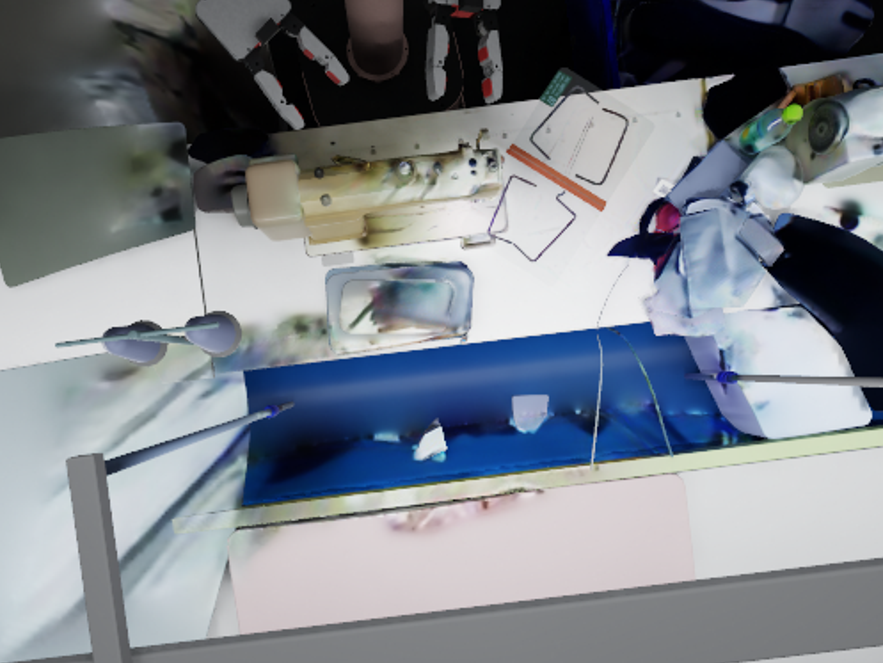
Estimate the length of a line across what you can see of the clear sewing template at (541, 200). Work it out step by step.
Real size: about 44.6 cm
Opposite edges: (505, 259), (609, 94)
Size in the image = sqrt((609 - 505)^2 + (259 - 94)^2) = 195 px
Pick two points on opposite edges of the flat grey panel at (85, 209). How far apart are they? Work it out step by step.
Real size: about 30.4 cm
Opposite edges: (75, 129), (92, 261)
Size in the image = sqrt((92 - 75)^2 + (261 - 129)^2) = 133 px
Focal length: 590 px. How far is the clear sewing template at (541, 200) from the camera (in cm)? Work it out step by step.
Depth = focal length * real size / size in the image = 590 * 44.6 / 195 = 134.9 cm
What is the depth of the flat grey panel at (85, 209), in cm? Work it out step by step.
Depth = focal length * real size / size in the image = 590 * 30.4 / 133 = 134.9 cm
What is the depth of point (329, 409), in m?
1.625
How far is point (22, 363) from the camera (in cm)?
140.0
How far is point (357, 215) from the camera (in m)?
1.207
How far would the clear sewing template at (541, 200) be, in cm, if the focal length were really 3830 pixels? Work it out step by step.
Depth = focal length * real size / size in the image = 3830 * 44.6 / 195 = 876.0 cm
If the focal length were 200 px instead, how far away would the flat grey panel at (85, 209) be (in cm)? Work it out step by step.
Depth = focal length * real size / size in the image = 200 * 30.4 / 133 = 45.7 cm
